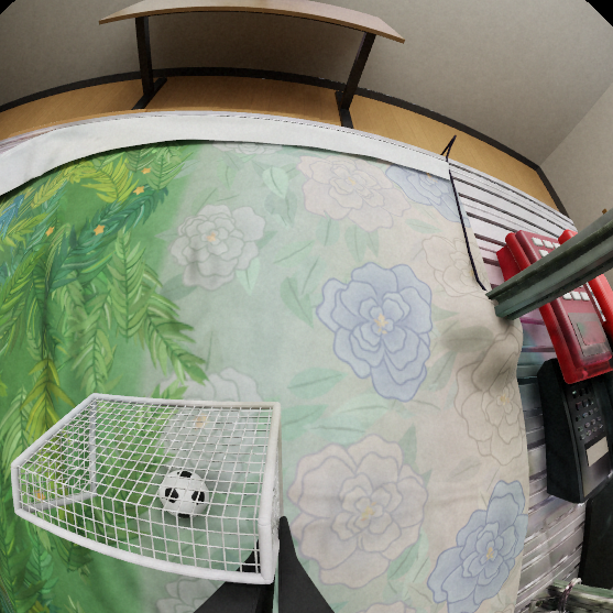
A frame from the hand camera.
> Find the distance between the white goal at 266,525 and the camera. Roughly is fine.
7 centimeters
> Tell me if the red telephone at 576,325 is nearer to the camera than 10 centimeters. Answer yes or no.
no
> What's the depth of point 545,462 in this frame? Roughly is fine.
24 centimeters
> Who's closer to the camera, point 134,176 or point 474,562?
point 474,562
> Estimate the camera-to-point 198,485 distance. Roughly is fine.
16 centimeters
